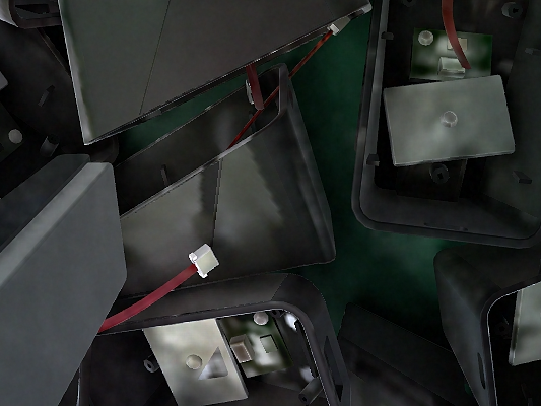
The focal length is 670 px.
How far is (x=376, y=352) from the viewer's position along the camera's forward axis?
0.166 meters

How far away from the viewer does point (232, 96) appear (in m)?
0.171

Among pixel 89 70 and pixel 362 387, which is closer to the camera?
pixel 89 70

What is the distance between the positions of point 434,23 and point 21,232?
121 millimetres

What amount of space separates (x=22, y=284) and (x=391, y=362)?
12.1 centimetres

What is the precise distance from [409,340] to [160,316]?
73mm

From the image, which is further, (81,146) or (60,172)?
(81,146)

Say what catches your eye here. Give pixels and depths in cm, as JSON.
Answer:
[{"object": "housing", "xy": [437, 123], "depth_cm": 15.2}]

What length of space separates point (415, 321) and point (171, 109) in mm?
91

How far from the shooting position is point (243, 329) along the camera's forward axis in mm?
161

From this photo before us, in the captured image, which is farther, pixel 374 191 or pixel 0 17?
pixel 374 191

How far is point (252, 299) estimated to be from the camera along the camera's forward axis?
0.457 feet

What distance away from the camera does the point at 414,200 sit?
16.3 centimetres

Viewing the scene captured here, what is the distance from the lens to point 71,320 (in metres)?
0.073

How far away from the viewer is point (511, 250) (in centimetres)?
16.4

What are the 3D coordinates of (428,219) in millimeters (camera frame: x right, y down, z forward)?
(34, 4, 144)

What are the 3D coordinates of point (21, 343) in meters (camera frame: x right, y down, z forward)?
(-0.023, 0.013, 0.061)

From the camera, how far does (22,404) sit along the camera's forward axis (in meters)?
0.061
